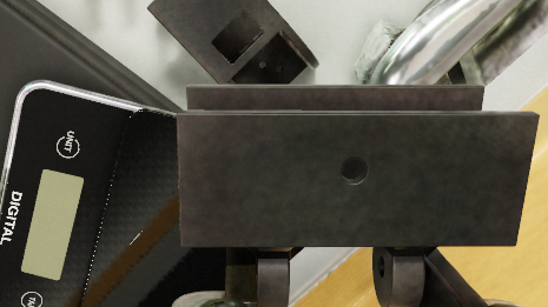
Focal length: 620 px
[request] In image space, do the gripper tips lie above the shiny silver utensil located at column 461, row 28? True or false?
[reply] false
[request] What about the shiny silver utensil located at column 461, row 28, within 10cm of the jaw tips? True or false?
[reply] false
